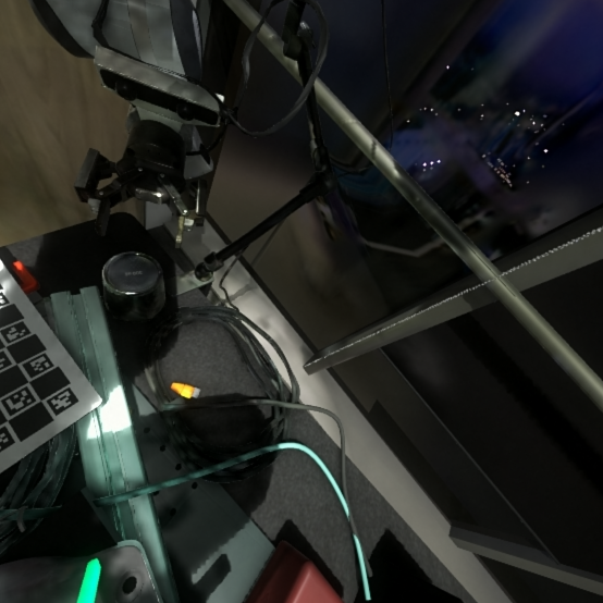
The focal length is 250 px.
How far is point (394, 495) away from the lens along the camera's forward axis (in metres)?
1.225

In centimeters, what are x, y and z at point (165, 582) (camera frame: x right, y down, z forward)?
(-10.8, 21.9, 21.3)

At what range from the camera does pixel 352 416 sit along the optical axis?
1285 millimetres

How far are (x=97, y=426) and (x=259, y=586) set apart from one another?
214 millimetres

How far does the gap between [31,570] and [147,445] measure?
0.107 metres

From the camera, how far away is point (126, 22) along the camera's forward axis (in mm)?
260

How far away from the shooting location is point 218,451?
0.283 m

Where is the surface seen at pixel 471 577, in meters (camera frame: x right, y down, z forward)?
(0.745, 1.206, 1.251)

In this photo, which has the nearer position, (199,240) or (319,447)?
(319,447)

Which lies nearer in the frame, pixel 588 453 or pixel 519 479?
pixel 588 453

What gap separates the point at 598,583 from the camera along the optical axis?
0.892 meters

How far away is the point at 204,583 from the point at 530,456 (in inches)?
39.18

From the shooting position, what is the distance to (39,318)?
0.750ft

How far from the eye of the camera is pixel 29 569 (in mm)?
163

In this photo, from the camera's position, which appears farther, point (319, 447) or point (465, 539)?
point (465, 539)

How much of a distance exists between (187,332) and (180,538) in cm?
20.6

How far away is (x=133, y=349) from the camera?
303 millimetres
